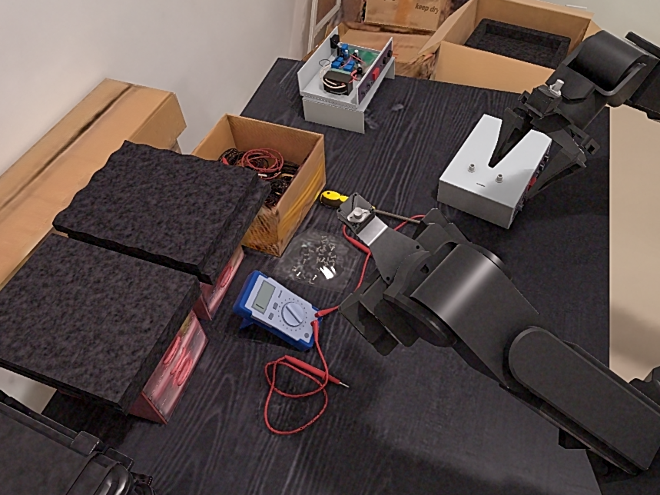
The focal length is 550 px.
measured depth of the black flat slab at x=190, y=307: 78 cm
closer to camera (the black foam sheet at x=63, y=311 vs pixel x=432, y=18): the black foam sheet at x=63, y=311
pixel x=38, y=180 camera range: 117 cm
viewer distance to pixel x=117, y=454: 58 cm
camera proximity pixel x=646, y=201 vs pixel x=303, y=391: pixel x=303, y=391
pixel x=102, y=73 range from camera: 138 cm
